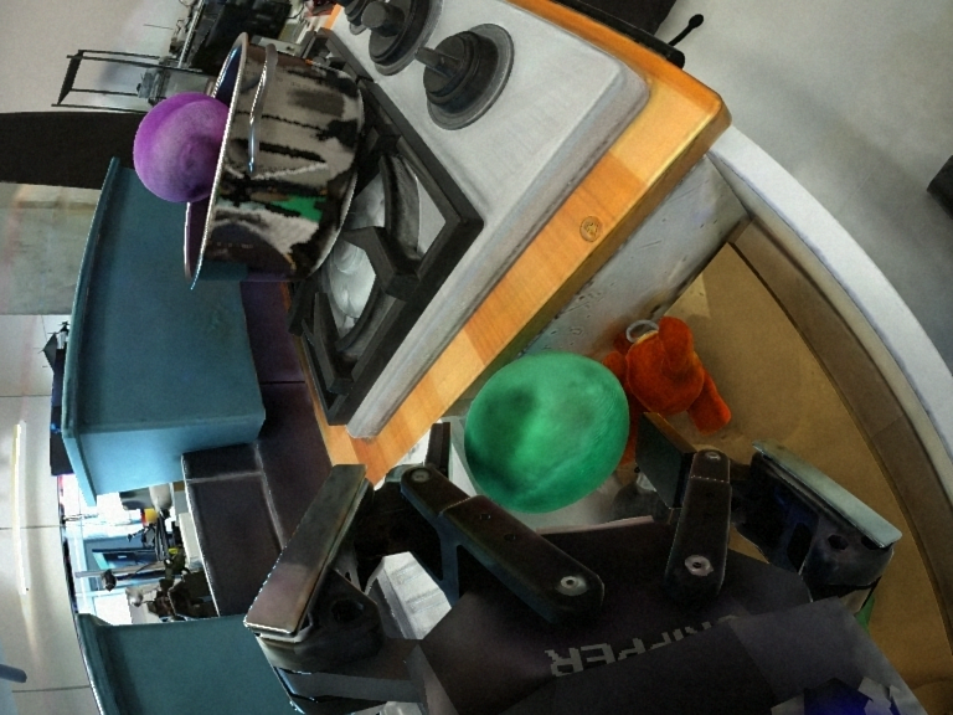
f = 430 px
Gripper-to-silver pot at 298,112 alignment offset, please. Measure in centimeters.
Left 9.8cm / up 12.8cm.
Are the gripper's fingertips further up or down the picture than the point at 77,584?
Up.
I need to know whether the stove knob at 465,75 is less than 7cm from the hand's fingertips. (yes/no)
No.
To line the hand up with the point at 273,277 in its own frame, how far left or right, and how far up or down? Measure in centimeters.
Left 12.4cm / up 5.8cm.
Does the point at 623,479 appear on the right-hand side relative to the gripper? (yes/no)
Yes.
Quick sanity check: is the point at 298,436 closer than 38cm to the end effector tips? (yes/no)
Yes.
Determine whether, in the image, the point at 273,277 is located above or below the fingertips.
Above.
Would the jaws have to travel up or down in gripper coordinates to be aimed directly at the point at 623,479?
Down.
